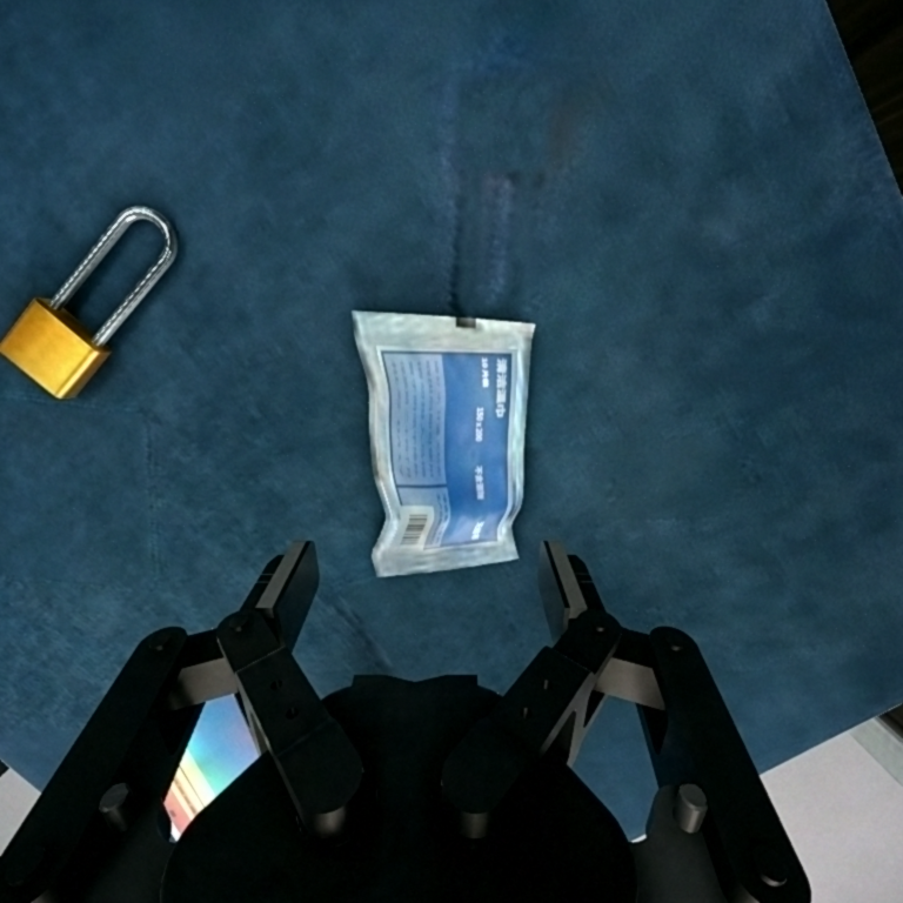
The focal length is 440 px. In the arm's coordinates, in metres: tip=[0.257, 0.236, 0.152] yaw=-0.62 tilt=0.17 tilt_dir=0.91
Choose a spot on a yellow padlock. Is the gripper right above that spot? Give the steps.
Yellow padlock: at (73, 345)
Going straight down, the gripper lands at: (433, 503)
Offset right in the picture ~ -0.168 m
Offset up in the picture ~ 0.079 m
Picture right, in the arm's axes = (cos(yaw), sin(yaw)) = (cos(-0.62), sin(-0.62)) = (0.814, -0.581)
Picture up, in the arm's axes = (-sin(yaw), cos(yaw)) = (0.581, 0.814)
Move = offset right * picture right + offset up * picture up = -0.168 * (0.814, -0.581) + 0.079 * (0.581, 0.814) = (-0.091, 0.162) m
Goal = tip + move = (0.257, 0.236) + (-0.091, 0.162) = (0.166, 0.398) m
Distance to move = sqrt((-0.091)**2 + 0.162**2) = 0.186 m
Lined up (within 0.02 m)? 0.186 >= 0.02, so no
